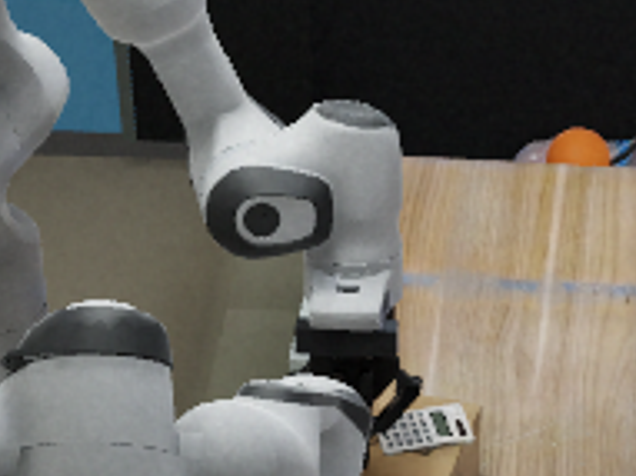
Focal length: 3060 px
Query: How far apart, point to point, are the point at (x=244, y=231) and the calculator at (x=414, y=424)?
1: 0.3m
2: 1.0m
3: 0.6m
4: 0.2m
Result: 1
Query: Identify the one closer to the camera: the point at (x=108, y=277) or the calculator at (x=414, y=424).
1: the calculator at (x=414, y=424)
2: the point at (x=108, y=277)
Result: 1
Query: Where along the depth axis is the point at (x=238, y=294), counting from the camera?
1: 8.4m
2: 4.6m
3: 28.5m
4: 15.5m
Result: 2
